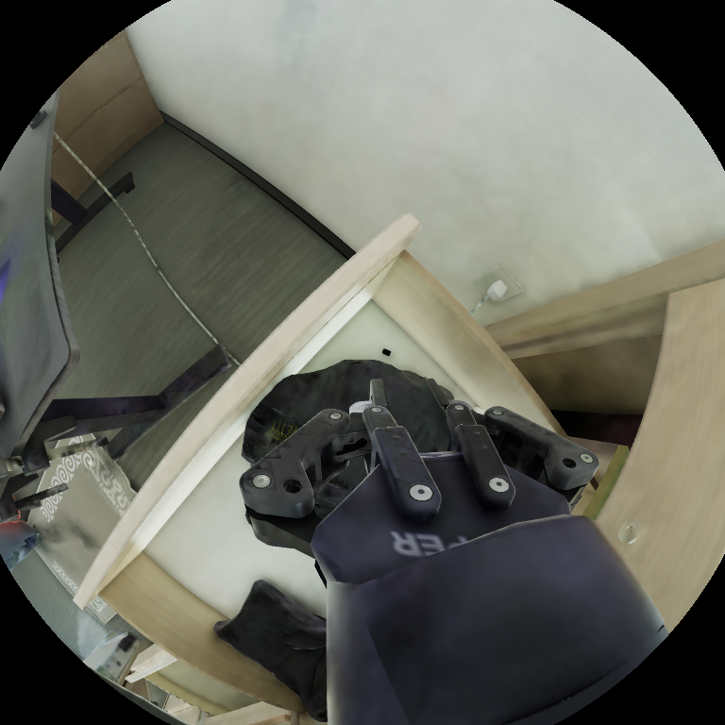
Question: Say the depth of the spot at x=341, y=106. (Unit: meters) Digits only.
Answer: 0.383

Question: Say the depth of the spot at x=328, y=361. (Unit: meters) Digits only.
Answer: 0.380

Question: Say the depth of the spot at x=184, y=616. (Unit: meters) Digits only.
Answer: 0.245

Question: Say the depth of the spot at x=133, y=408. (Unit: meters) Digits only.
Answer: 0.552

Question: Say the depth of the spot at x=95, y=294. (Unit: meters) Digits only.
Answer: 0.761

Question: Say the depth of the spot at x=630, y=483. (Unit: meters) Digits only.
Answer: 0.123

